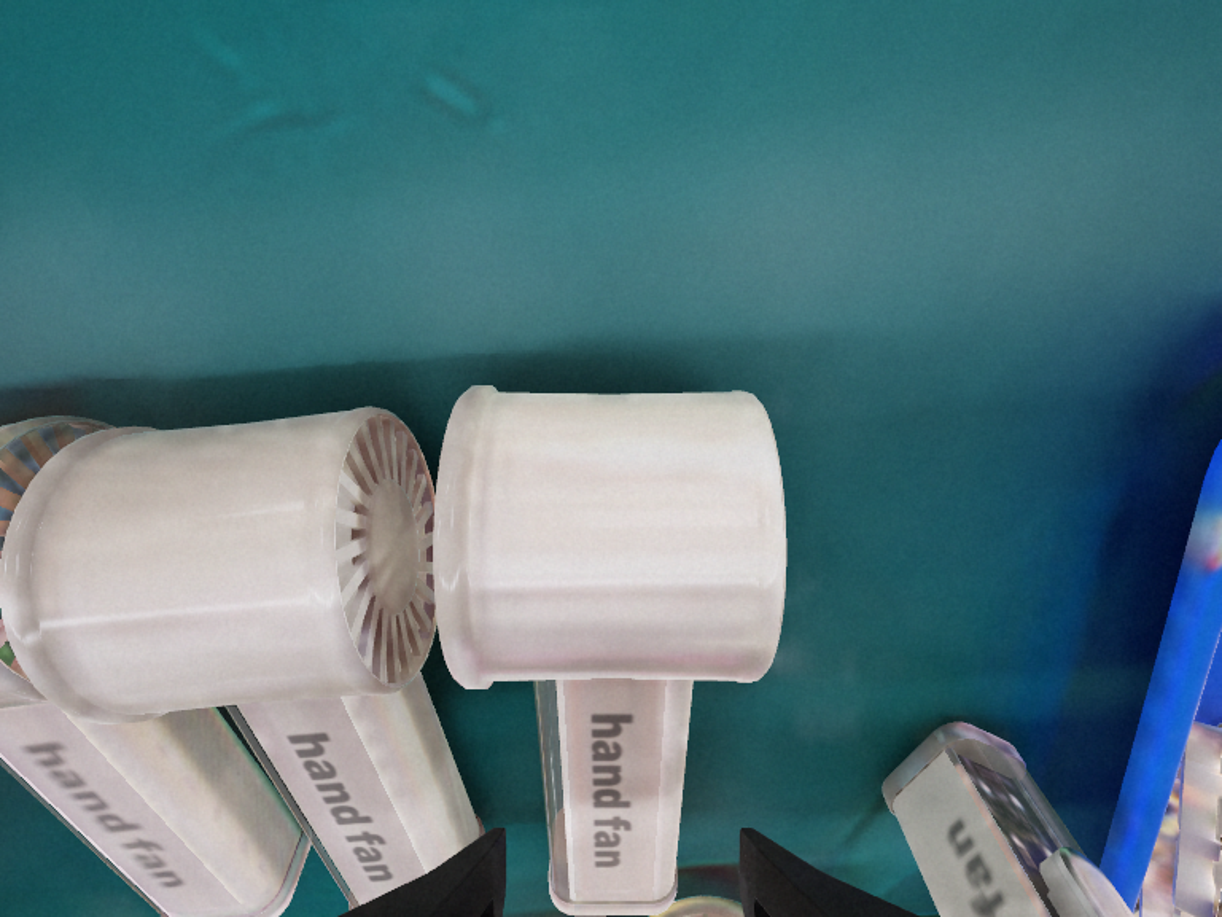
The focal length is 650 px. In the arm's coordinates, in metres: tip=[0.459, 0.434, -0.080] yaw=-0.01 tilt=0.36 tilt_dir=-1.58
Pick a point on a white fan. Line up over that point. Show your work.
White fan: pixel (953, 833)
Where the gripper would land: (621, 794)
Error right in the picture ≈ 0.090 m
Error up in the picture ≈ -0.026 m
Picture right, in the arm's axes = (cos(yaw), sin(yaw)) = (cos(-0.01), sin(-0.01)) = (1.000, -0.010)
Picture up, in the arm's axes = (-sin(yaw), cos(yaw)) = (0.010, 1.000)
Move = error right * picture right + error up * picture up = 0.090 * (1.000, -0.010) + (-0.026) * (0.010, 1.000) = (0.090, -0.027) m
Goal = tip + move = (0.459, 0.434) + (0.090, -0.027) = (0.549, 0.407) m
Length of the move = sqrt(0.090^2 + (-0.027)^2) = 0.094 m
Lined up before moving (within 0.02 m)? 0.094 >= 0.02, so no
